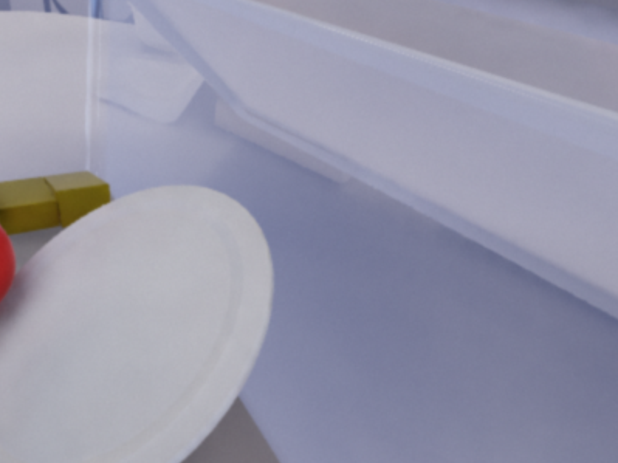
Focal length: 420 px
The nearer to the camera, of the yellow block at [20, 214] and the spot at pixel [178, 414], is the spot at pixel [178, 414].
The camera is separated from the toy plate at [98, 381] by 10.1 cm.
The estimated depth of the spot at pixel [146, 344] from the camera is 10.6 cm.
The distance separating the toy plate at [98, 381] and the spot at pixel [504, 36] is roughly 12.7 cm.
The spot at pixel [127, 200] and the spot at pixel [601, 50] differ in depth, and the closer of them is the spot at pixel [601, 50].
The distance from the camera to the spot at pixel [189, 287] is 11.6 cm.
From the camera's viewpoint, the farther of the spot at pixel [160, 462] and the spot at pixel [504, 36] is the spot at pixel [504, 36].
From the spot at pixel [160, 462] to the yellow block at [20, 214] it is 15.8 cm.
